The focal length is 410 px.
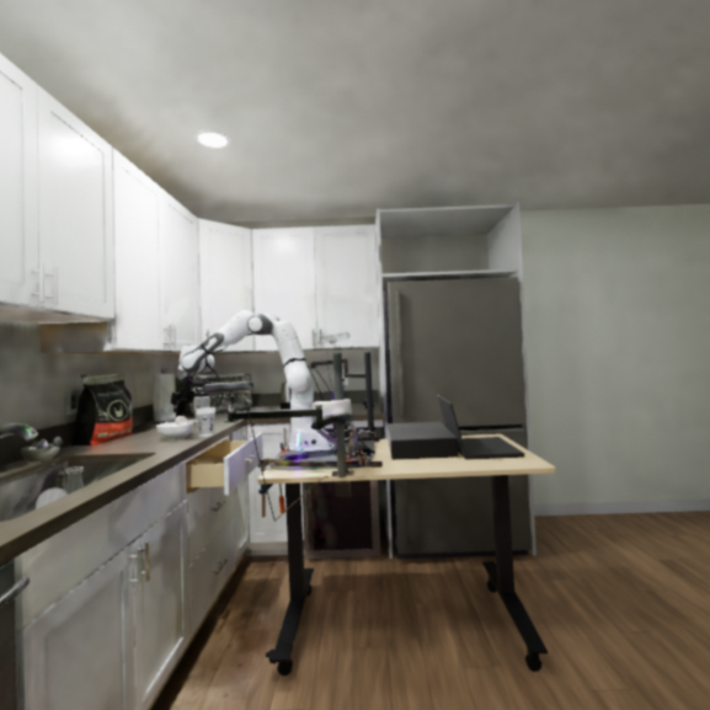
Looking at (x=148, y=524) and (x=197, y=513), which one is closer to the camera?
(x=148, y=524)

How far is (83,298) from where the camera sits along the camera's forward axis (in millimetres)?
1612

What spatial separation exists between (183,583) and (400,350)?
5.298 feet

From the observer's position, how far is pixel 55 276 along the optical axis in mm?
1414

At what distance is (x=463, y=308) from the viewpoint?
2.592m

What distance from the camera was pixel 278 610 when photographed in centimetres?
217.4

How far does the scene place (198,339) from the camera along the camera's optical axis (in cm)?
270.9

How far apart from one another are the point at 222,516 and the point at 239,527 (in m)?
0.365

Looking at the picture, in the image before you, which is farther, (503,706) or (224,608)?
(224,608)

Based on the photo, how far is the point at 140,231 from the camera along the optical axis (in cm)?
204.2

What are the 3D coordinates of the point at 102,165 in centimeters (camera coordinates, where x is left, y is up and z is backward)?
(107.3, 81.0, -174.9)

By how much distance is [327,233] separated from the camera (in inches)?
117.95

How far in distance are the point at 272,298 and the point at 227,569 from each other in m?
1.740

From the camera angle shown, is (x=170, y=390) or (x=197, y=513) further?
(x=170, y=390)

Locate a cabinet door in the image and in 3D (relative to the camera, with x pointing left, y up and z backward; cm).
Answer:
[139, 331], at (104.3, 11.7, -201.2)

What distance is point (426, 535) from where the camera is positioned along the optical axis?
2.591m

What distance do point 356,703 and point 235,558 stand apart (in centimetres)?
108.2

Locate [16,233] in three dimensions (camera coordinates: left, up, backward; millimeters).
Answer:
(1069, 387, -1308)
